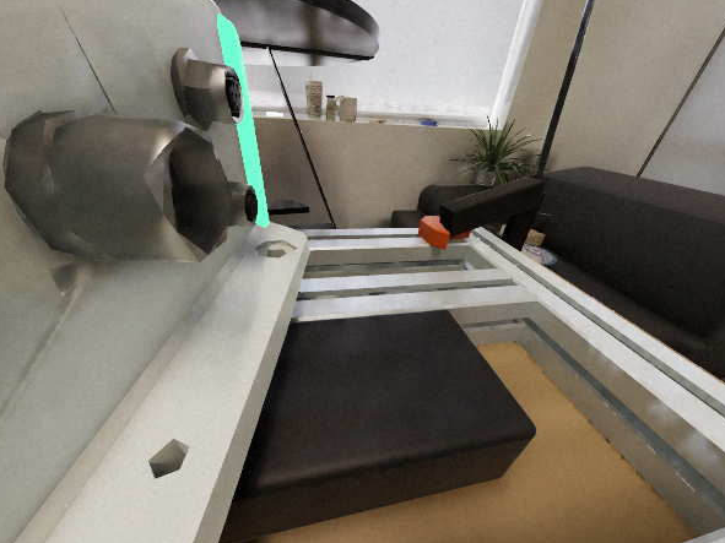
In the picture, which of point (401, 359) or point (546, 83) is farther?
point (546, 83)

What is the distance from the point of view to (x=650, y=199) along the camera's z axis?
3.071ft

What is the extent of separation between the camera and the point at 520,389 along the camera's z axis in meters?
0.135

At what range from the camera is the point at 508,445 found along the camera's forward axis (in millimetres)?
82

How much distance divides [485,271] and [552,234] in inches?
52.81

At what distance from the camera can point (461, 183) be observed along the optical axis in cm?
163.4

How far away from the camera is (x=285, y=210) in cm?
98.5

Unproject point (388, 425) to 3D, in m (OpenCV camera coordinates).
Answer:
(0.008, 0.047, 0.079)

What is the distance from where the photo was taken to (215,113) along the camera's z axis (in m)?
0.067

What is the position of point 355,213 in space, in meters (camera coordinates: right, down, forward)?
(-0.046, -0.348, 1.588)

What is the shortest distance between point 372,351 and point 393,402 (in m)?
0.022

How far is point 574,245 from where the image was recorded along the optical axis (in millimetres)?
1128

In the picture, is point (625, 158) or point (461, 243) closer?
point (461, 243)

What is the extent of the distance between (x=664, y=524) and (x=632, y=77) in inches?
70.87

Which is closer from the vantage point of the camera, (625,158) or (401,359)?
(401,359)

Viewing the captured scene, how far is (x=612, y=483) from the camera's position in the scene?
10.2 centimetres

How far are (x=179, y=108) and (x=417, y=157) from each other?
1.589m
